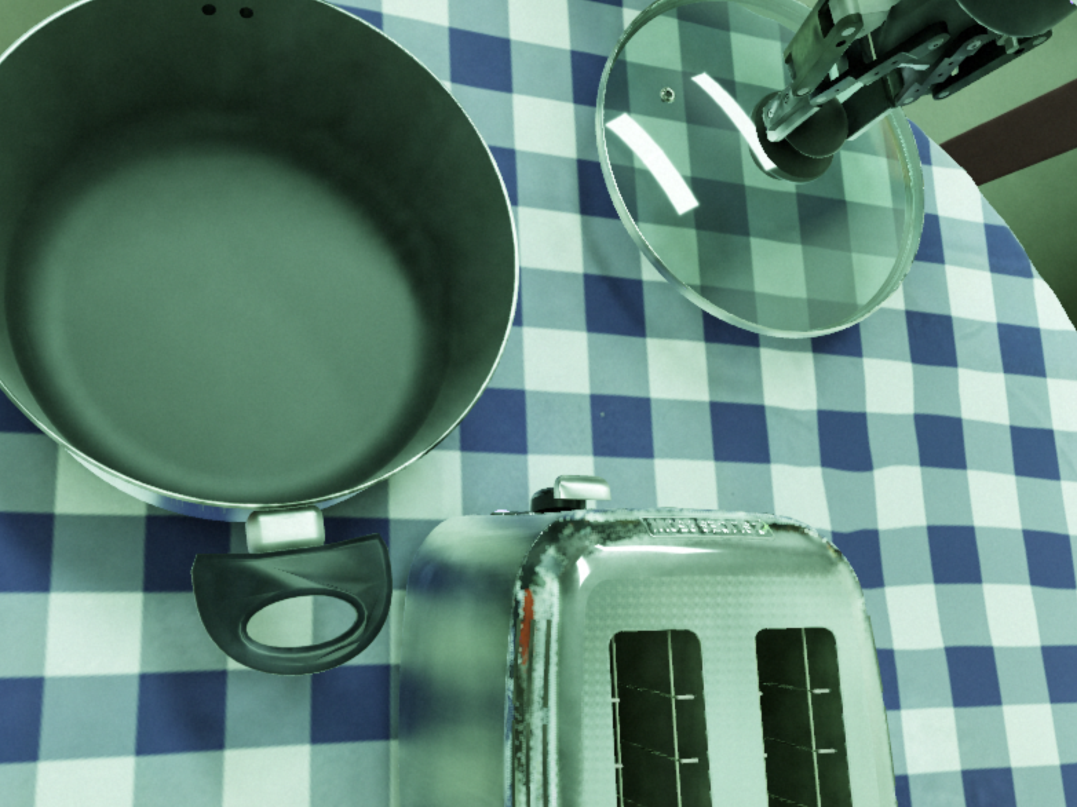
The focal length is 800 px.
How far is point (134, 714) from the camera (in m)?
0.397
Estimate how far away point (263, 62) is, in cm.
41.4
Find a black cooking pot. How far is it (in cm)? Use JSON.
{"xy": [226, 233], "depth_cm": 44.9}
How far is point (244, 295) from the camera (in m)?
0.446
